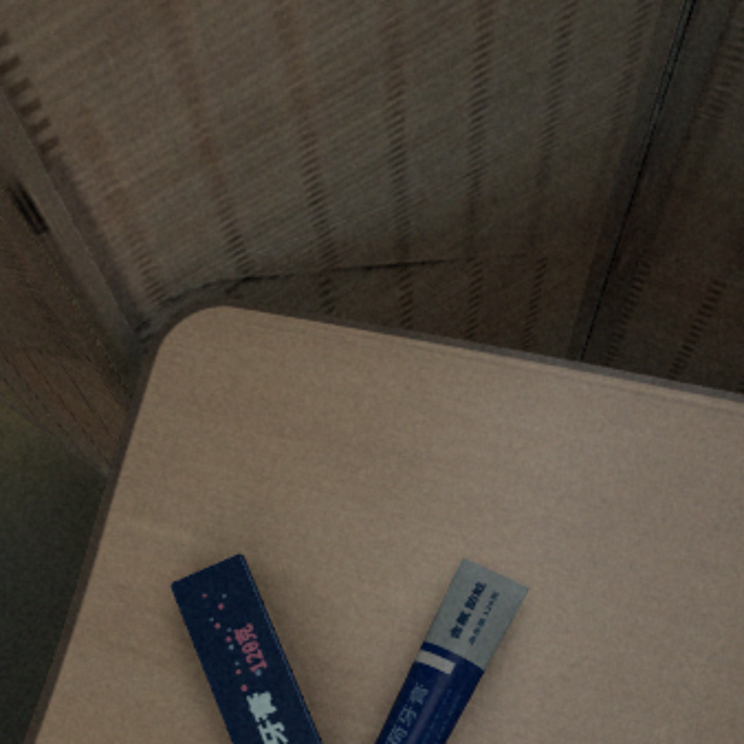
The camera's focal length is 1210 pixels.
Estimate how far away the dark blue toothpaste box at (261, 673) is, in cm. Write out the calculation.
Physical span ≈ 5.0 cm
Edge pixels: (213, 694), (290, 662)
Apparent span = √((290 − 213)² + (694 − 662)²) = 83 px
Depth = focal length × physical span ÷ apparent span = 1210 × 5.0 ÷ 83 = 72.9 cm
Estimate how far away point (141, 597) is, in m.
0.793
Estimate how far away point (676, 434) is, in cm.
75.6
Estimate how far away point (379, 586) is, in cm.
76.6
